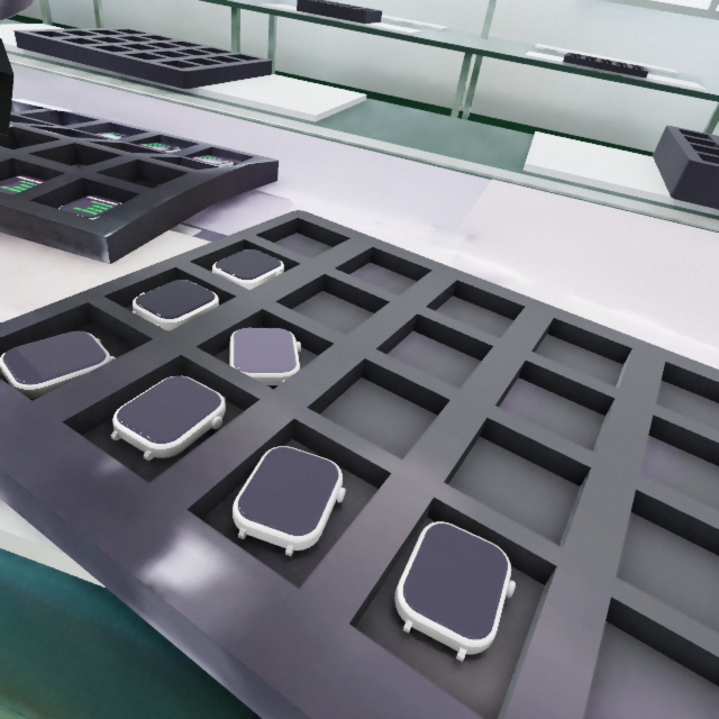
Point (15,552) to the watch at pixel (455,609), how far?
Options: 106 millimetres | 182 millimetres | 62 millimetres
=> 182 millimetres
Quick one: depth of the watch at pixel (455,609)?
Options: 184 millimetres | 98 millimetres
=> 184 millimetres
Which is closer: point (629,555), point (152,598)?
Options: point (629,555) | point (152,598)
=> point (152,598)
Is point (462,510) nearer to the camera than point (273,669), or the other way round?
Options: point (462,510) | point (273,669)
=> point (273,669)
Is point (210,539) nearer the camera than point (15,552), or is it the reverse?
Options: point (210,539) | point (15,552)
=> point (210,539)
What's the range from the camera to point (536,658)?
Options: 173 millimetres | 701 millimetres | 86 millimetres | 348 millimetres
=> 173 millimetres
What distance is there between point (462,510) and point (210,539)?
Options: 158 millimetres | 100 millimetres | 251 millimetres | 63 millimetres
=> 100 millimetres
